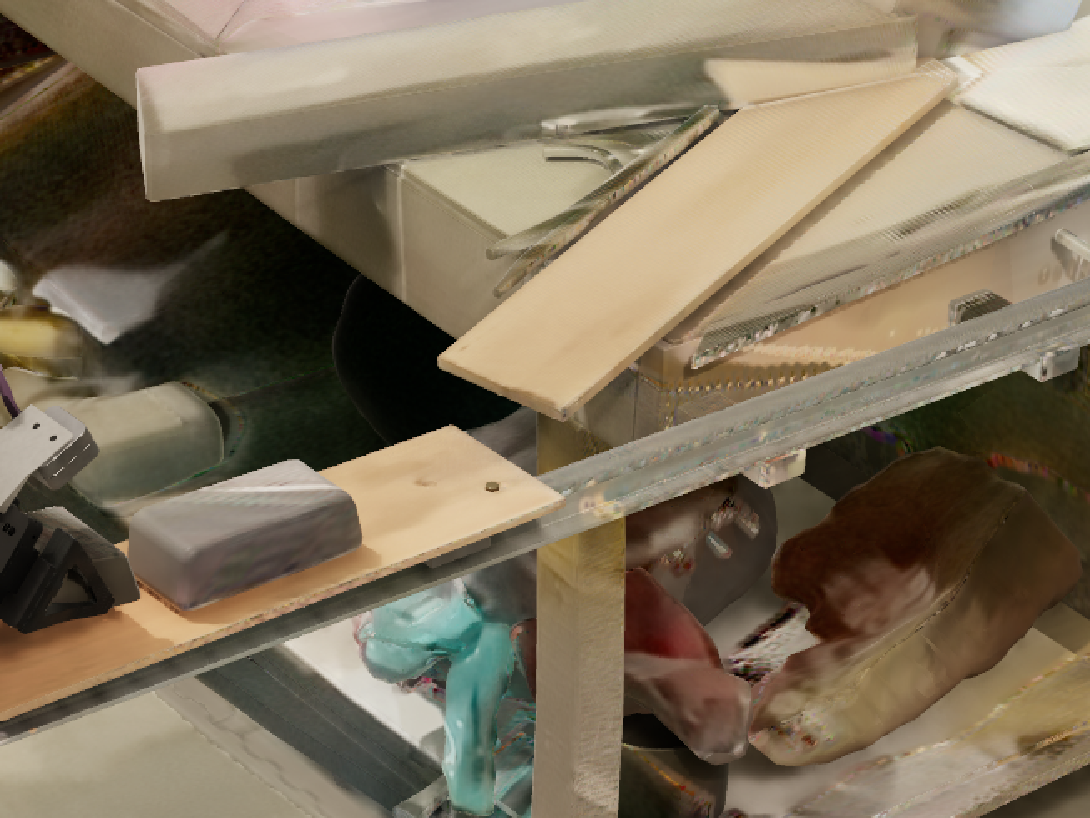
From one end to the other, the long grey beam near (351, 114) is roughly 0.64 m.
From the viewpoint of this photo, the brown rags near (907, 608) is 4.28 m away.
